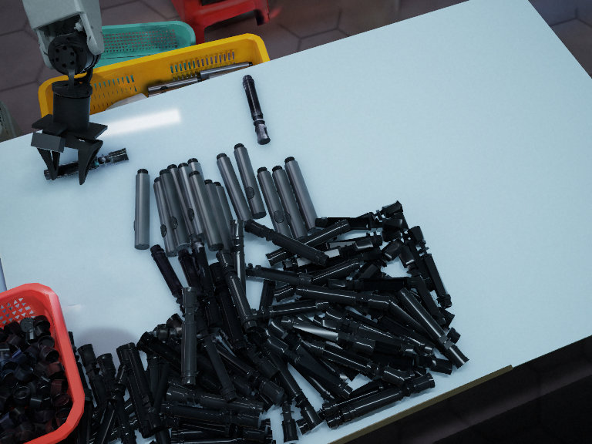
Query: Is the black plastic tube at (265, 390) or the yellow crate at (146, 68) the nearer one?
A. the yellow crate
B. the black plastic tube
Result: B.
Query: Please report the distance between the lens and pixel (311, 331).
A. 63.9 centimeters
B. 102.6 centimeters
Result: B.
Query: Tell me which of pixel (398, 279) and pixel (183, 45) sits nearer to the lens.
A. pixel (183, 45)
B. pixel (398, 279)
Result: B.
Query: From where this photo was taken, how far away is pixel (264, 385)?
A. 98.3 centimeters
B. 333.9 centimeters
C. 181.2 centimeters
Result: A.
Query: Checking: how far is pixel (392, 346) from my camera right now?
A. 57.4 centimeters
B. 18.0 centimeters
C. 102.4 centimeters
D. 32.1 centimeters
Result: C.
